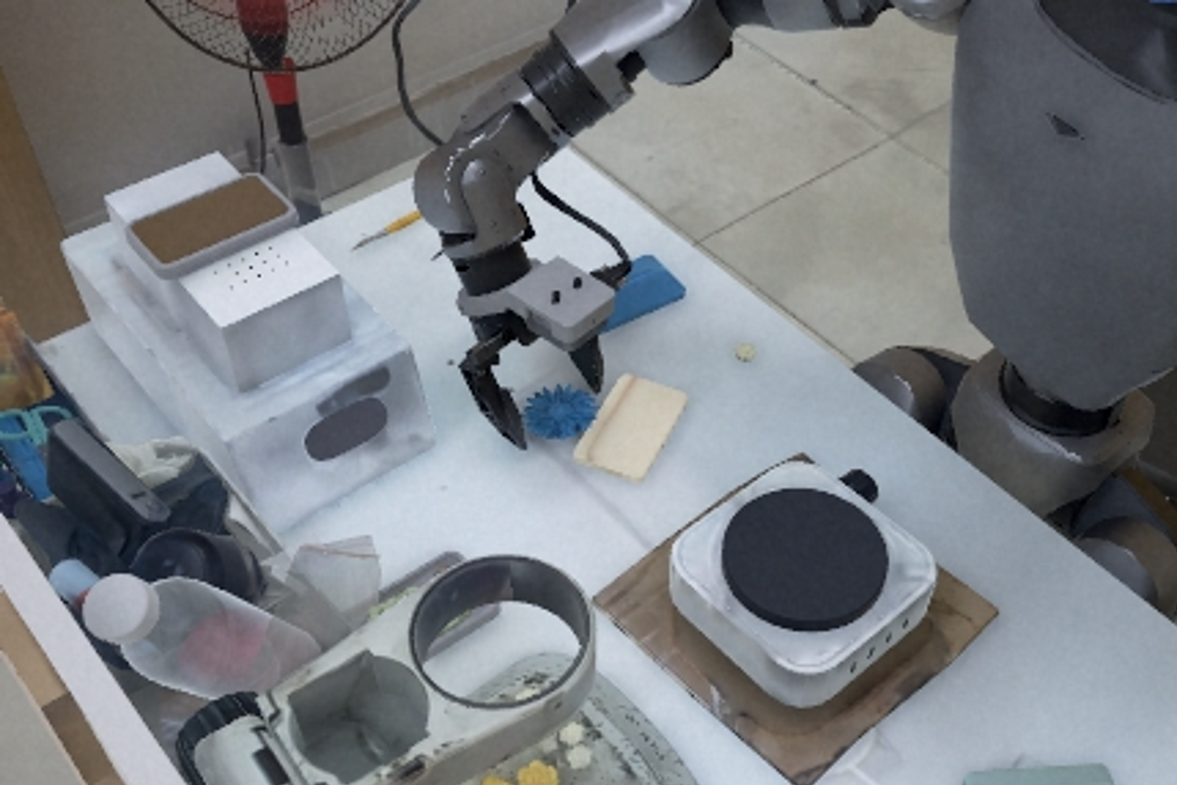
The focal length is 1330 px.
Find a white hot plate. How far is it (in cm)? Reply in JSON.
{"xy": [816, 588], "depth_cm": 81.4}
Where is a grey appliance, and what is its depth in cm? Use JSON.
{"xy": [338, 753], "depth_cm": 59.9}
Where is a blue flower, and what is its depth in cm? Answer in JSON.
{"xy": [544, 413], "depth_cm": 96.7}
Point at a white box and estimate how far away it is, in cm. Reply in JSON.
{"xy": [278, 278], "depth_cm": 85.5}
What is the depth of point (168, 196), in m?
0.903
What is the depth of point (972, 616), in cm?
87.8
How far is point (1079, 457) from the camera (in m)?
0.981
